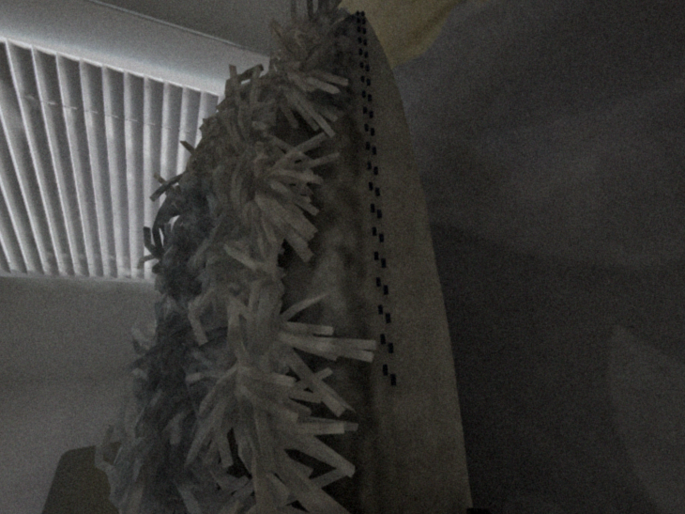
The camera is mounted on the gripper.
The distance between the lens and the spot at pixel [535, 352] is 17cm.
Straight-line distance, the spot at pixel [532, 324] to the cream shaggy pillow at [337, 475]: 12cm.
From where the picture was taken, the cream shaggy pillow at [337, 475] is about 10cm away.
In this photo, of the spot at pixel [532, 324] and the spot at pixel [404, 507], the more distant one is the spot at pixel [532, 324].
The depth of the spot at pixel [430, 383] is 13cm.
